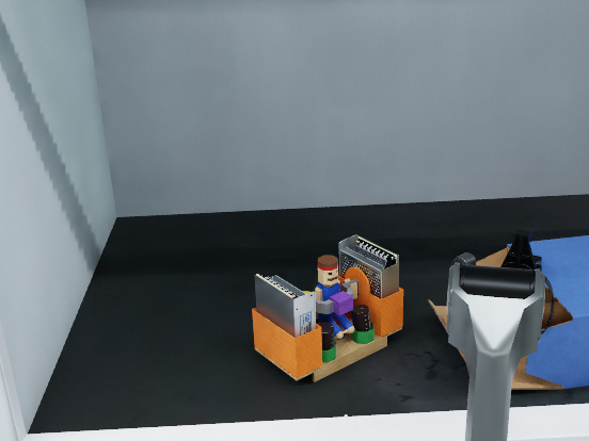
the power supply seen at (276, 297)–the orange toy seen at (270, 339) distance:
7.9 centimetres
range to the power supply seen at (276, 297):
115.1 centimetres
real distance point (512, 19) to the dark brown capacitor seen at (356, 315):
77.5 centimetres
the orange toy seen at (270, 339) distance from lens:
119.1 centimetres
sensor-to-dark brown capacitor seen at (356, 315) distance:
122.3 centimetres
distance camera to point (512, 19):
162.6 centimetres
